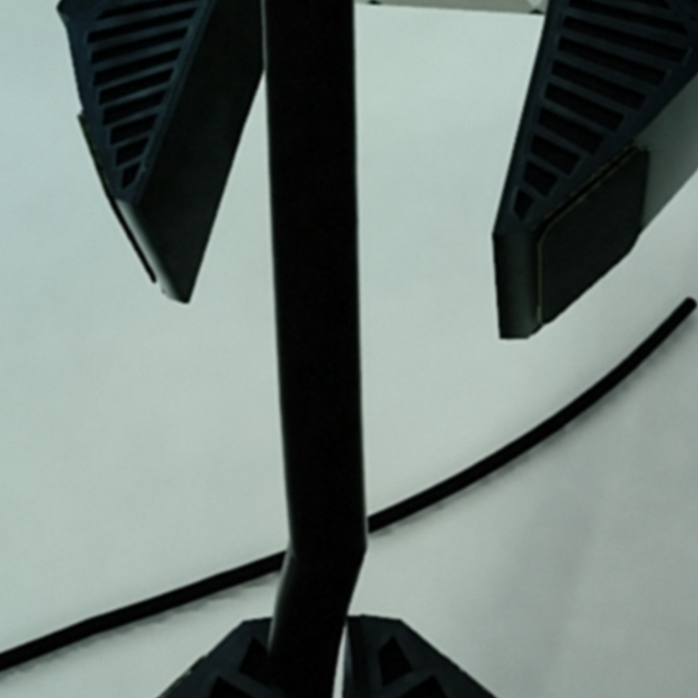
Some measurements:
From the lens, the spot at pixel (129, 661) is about 12.0 inches away.
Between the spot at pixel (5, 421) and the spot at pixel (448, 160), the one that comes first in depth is the spot at pixel (5, 421).
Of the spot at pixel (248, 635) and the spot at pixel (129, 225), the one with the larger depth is the spot at pixel (129, 225).
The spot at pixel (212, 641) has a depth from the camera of 12.2 inches.
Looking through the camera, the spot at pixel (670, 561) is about 12.7 inches away.
